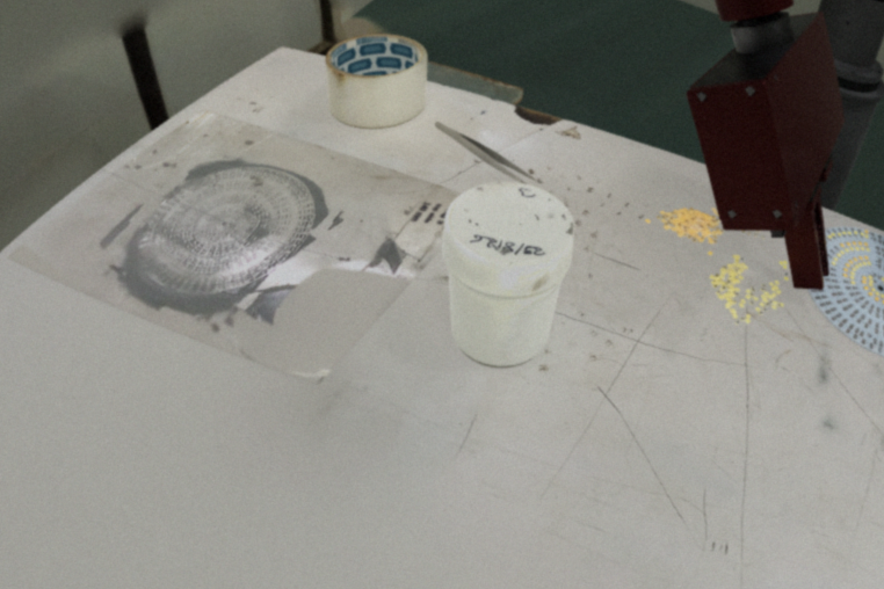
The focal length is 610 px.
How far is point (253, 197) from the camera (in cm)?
44.1
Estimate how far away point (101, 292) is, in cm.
36.3
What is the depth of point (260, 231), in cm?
41.5
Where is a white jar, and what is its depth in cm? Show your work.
Location: (506, 341)
Edges: (451, 315), (550, 324)
Apparent size = sqrt((550 - 451)^2 + (324 - 315)^2) = 99 px
True size ≈ 5.6 cm
Depth = focal length * true size / apparent size = 610 * 5.6 / 99 = 34.5 cm
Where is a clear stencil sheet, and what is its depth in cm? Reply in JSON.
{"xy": [331, 239], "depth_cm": 41.3}
